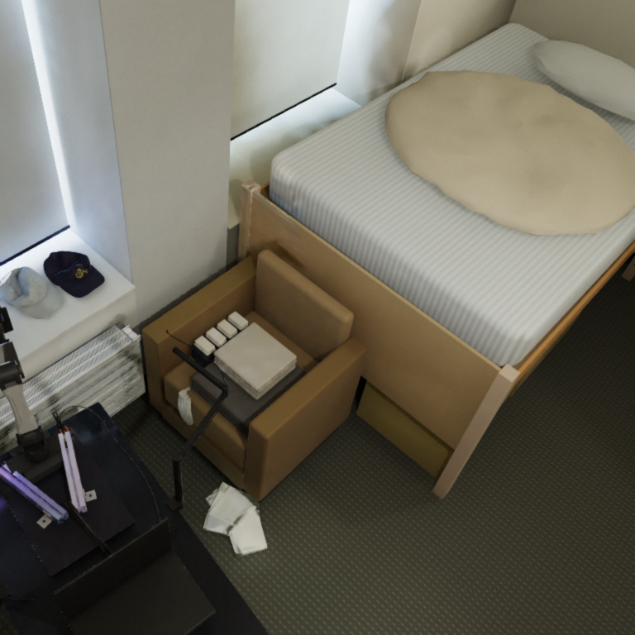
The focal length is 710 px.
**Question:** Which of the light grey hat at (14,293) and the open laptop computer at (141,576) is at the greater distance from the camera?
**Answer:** The light grey hat

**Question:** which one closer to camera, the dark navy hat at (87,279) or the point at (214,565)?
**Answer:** The point at (214,565)

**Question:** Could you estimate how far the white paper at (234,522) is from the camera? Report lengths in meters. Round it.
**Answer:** 3.2 metres

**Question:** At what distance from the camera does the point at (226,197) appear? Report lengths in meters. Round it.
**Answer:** 3.1 metres

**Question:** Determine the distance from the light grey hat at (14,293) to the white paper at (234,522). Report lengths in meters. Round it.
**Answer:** 1.4 metres

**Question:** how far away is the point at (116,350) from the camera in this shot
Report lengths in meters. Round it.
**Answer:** 3.0 metres

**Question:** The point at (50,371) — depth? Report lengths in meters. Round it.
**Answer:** 2.9 metres

